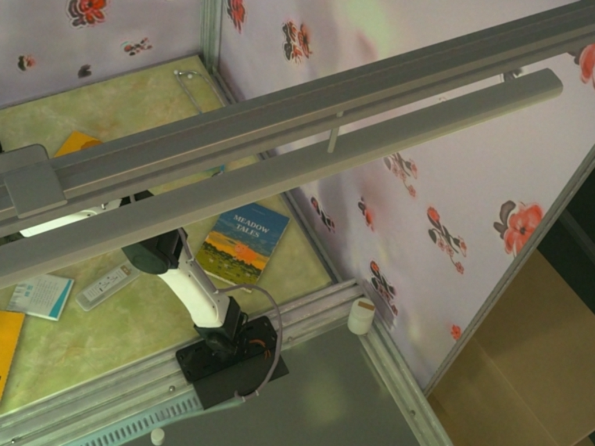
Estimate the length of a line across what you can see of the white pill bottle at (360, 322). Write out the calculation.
Real size ≈ 4.7 cm
Opposite edges: (348, 319), (370, 325)
Size in pixels = √((370 − 348)² + (325 − 319)²) = 23 px
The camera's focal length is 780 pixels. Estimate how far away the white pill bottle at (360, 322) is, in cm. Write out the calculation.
Depth = focal length × real size ÷ size in pixels = 780 × 4.7 ÷ 23 = 159.4 cm
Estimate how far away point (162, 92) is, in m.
1.891
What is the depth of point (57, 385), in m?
1.465
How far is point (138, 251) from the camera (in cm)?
119.4
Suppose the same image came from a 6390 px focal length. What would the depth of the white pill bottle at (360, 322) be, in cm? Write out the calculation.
Depth = focal length × real size ÷ size in pixels = 6390 × 4.7 ÷ 23 = 1305.8 cm
